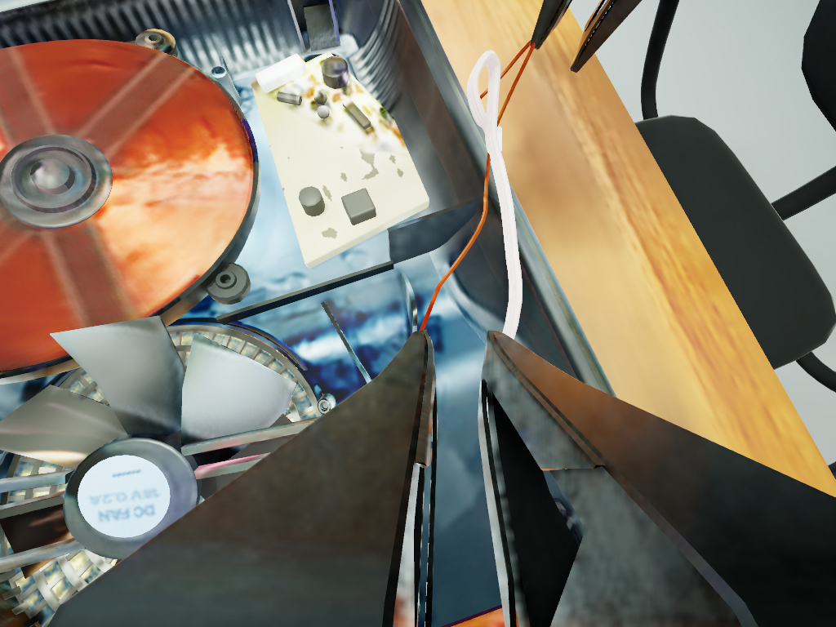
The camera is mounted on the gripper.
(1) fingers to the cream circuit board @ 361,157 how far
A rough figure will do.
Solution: About 13 cm.
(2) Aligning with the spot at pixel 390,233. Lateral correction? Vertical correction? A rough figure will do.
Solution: 2 cm to the left, then 0 cm up.
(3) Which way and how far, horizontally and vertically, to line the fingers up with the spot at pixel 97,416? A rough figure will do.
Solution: 12 cm to the left, then 5 cm down.
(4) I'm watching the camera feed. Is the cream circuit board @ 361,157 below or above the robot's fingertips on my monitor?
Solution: Above.
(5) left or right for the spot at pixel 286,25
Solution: Left.
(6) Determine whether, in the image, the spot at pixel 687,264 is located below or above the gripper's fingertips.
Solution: Above.
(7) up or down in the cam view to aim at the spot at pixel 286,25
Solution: Up.
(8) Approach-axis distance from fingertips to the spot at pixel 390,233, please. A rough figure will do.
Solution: About 8 cm.
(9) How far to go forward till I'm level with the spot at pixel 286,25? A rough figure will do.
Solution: About 19 cm.
